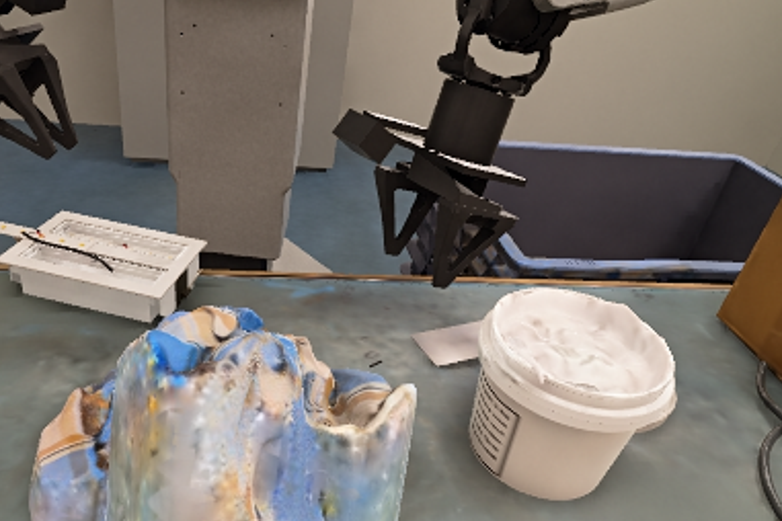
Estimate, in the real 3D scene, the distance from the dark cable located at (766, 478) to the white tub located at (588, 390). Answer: 21.0 centimetres.
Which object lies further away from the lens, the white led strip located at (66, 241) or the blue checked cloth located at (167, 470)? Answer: The white led strip.
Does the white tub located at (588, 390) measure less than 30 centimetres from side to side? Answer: Yes.
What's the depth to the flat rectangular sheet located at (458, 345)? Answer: 57.7 centimetres.
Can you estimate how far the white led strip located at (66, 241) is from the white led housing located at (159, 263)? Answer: 9.1 centimetres.
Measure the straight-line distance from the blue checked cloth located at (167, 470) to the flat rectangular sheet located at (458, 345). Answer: 33.4 centimetres.
